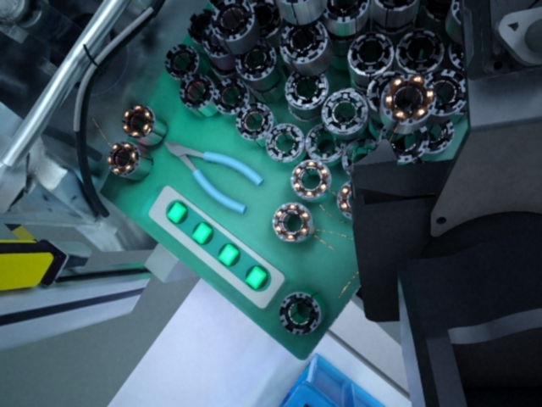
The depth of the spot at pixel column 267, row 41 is 35.0 centimeters.
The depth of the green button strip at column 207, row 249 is 39.0 centimeters.
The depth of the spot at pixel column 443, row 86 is 31.2 centimeters.
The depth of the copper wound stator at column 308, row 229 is 34.5 centimeters.
